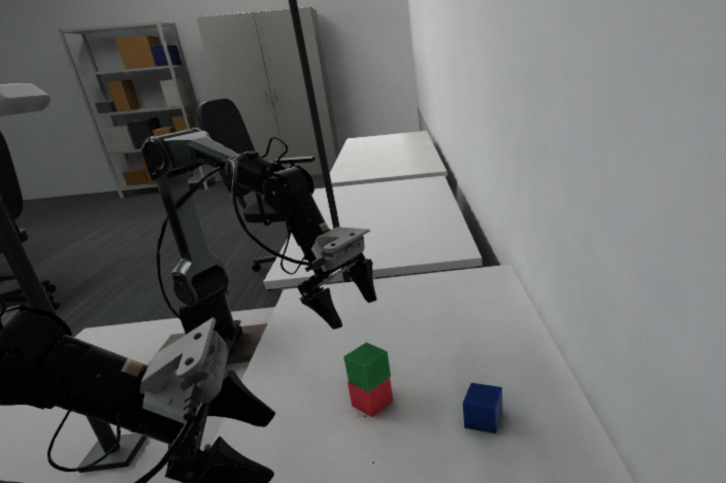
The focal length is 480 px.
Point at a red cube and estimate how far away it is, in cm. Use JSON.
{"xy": [366, 403], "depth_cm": 76.9}
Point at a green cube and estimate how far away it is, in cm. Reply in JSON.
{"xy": [368, 367], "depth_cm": 74.1}
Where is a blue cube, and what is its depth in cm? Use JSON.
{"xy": [479, 399], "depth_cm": 72.0}
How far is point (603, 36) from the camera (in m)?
0.568
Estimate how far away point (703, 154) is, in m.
0.404
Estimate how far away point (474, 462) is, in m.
0.673
